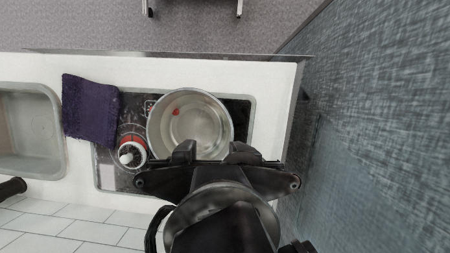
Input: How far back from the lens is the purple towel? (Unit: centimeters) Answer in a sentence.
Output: The range from the camera to the purple towel is 26.2cm.
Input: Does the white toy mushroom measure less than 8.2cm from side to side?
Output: yes
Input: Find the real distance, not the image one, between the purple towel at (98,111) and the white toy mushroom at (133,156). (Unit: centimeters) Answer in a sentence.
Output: A straight line from the purple towel at (98,111) to the white toy mushroom at (133,156) would be 9.4cm long.
